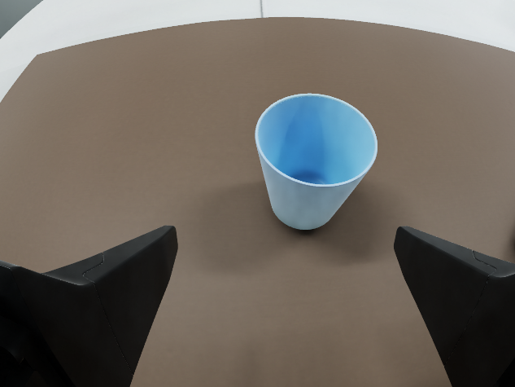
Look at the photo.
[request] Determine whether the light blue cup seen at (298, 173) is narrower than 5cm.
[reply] no
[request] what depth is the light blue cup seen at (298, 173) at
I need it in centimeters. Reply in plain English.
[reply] It's 25.2cm away.
